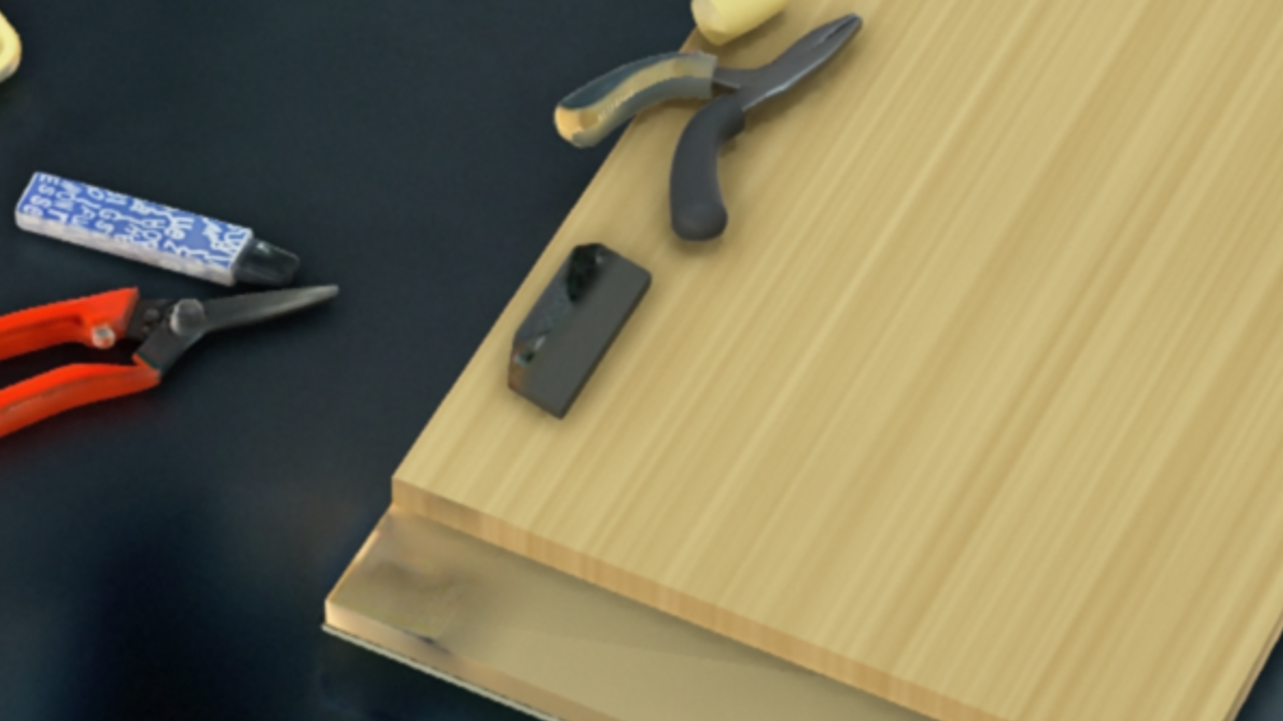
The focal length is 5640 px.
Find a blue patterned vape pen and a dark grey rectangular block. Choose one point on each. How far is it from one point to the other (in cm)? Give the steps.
Blue patterned vape pen: pixel (246, 261), depth ~ 208.5 cm
Dark grey rectangular block: pixel (569, 341), depth ~ 201.8 cm
Difference in the image plane ~ 11.9 cm
Depth difference = 208.5 - 201.8 = 6.7 cm
Total distance = sqrt(difference in the image plane**2 + depth difference**2) = sqrt(11.9**2 + 6.7**2) = 13.7 cm
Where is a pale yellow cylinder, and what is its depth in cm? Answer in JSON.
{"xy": [728, 18], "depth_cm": 210.4}
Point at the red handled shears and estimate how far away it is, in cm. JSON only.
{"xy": [158, 326], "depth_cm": 207.2}
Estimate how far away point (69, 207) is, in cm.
210.5
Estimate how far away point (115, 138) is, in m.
2.145
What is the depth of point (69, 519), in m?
2.024
